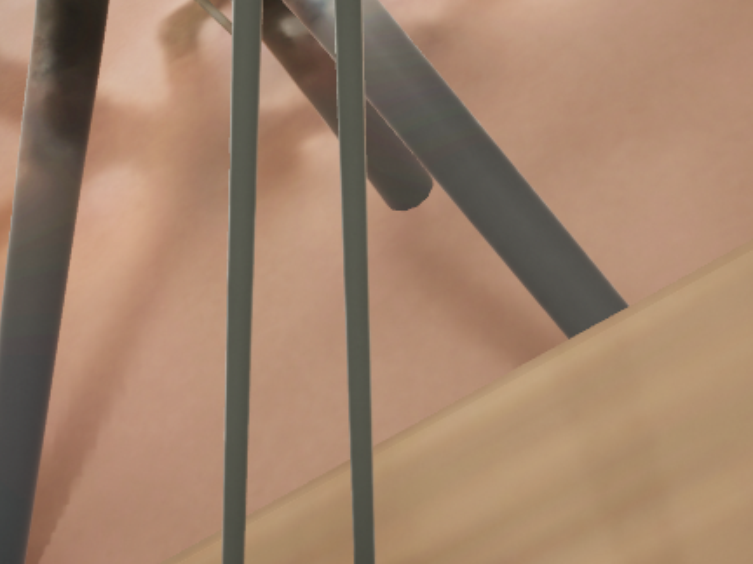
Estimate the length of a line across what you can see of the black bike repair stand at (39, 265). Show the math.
Real size ≈ 3.1 cm
Edges: (7, 262), (69, 269)
Size in the image = sqrt((69 - 7)^2 + (269 - 262)^2) = 62 px
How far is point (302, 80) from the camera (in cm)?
58.0
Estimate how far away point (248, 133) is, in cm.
7.5
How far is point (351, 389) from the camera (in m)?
0.09
